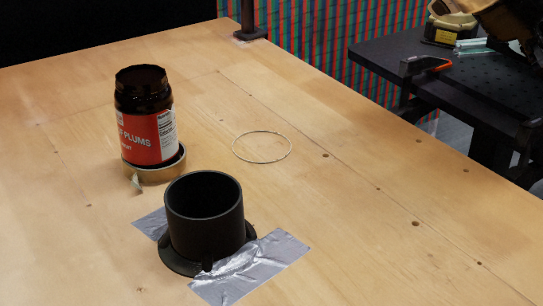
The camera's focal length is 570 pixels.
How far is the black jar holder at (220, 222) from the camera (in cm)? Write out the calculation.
True size ≈ 9.7 cm
Opposite edges: (183, 174), (214, 262)
Size in the image = √((214 − 183)² + (262 − 174)²) = 93 px
Depth = focal length × true size / size in the image = 570 × 9.7 / 93 = 59.5 cm
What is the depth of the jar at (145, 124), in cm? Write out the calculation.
True size ≈ 12.7 cm
Opposite edges: (139, 64), (151, 169)
Size in the image = √((151 − 139)² + (169 − 64)²) = 106 px
Depth = focal length × true size / size in the image = 570 × 12.7 / 106 = 68.3 cm
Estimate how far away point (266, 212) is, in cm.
65.1
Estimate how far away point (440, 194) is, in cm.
67.0
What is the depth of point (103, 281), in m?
0.57
